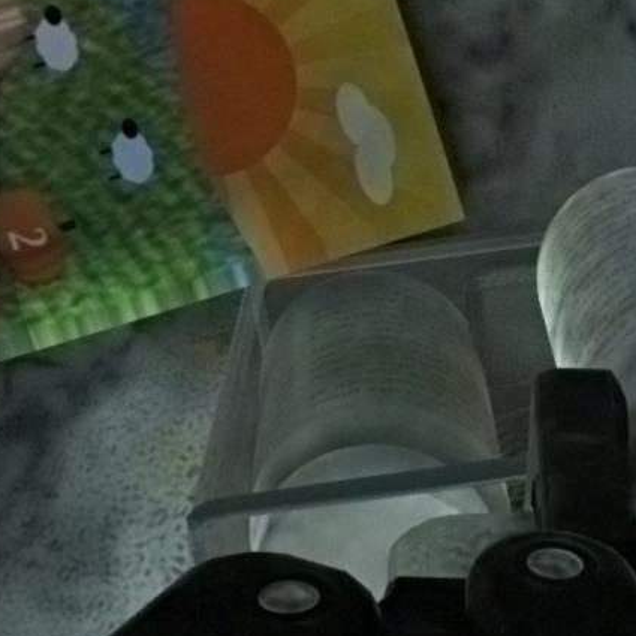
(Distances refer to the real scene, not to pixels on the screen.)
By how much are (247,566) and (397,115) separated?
10.58 inches

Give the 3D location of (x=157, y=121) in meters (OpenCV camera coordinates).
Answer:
(-0.034, -0.042, 0.388)

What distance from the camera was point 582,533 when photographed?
132mm

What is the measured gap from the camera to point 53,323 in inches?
15.77

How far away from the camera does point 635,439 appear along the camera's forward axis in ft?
0.536

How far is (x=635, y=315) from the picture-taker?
18.4cm

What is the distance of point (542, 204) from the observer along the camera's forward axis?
40.8cm

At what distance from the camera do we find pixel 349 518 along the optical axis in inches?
12.72

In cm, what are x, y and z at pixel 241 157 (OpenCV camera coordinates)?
(-1.6, -3.5, 38.8)

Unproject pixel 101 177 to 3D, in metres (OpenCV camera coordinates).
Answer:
(-0.047, -0.031, 0.392)

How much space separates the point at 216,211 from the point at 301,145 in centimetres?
2.4

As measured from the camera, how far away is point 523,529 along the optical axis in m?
0.138

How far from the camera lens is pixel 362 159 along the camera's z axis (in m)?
0.384

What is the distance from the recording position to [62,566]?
447mm
